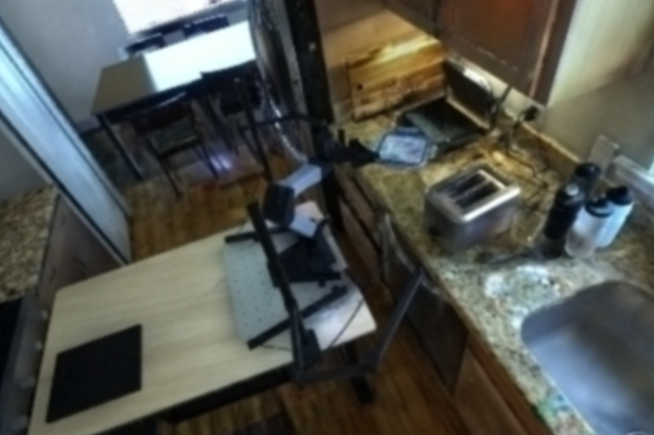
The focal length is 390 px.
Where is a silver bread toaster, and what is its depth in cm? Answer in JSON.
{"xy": [471, 190], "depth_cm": 128.2}
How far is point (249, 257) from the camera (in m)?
1.625
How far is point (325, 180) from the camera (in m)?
2.320
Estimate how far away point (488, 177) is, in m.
1.306
